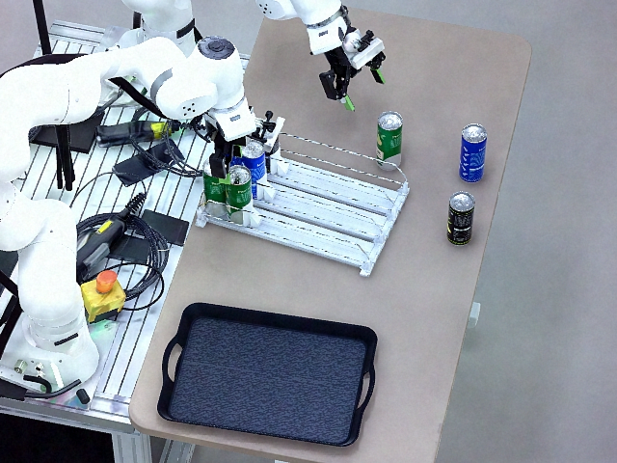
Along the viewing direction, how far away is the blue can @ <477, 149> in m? 4.54
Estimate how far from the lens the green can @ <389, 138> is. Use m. 4.57
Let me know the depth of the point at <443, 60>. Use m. 4.85
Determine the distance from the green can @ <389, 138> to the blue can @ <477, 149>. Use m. 0.18
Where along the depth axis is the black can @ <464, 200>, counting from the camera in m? 4.45
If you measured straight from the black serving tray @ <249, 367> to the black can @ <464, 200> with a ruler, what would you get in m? 0.56
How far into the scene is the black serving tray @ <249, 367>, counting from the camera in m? 4.32
